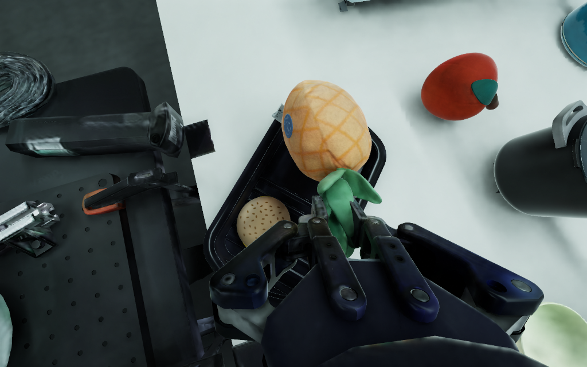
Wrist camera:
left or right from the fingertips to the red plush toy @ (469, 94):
right
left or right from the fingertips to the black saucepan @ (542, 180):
right
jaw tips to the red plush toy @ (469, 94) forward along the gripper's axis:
10.8 cm
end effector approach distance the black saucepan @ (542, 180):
6.0 cm
